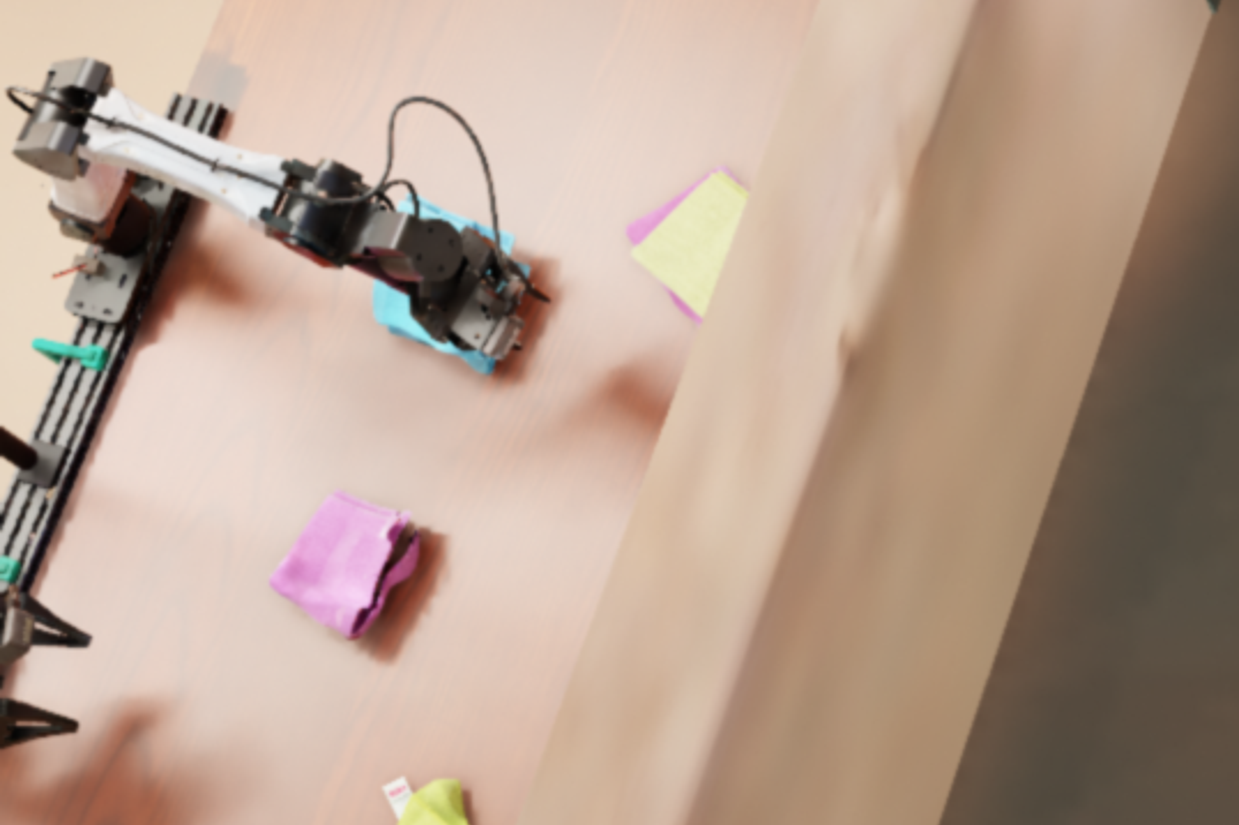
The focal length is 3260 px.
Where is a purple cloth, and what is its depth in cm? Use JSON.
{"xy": [332, 561], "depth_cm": 316.9}
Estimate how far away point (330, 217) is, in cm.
292.1
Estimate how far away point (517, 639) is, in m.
3.111
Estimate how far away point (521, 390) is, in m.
3.198
